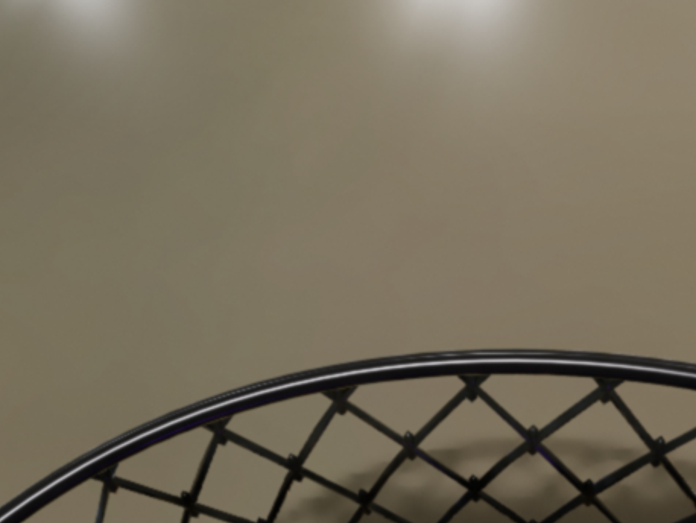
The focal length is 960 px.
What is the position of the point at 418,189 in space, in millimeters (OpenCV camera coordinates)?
(18, -19, 252)

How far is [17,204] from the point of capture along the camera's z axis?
0.272m

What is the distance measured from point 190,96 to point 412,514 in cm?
14.4

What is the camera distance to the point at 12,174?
278mm

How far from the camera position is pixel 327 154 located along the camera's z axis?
26.4 centimetres

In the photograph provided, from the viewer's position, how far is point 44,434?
0.229m

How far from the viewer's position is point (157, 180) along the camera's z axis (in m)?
0.268

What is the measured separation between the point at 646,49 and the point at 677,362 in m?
0.191

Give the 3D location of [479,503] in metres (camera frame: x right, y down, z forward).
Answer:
(0.028, 0.052, 0.204)

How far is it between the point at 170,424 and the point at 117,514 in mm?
125

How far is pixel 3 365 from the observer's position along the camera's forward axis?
0.793 feet

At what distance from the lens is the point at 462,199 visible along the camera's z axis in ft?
0.815

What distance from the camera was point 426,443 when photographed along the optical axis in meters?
0.213

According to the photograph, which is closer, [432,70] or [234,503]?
[234,503]

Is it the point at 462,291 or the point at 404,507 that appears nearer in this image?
the point at 404,507

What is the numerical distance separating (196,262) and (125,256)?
2.1 cm

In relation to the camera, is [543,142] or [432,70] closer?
[543,142]
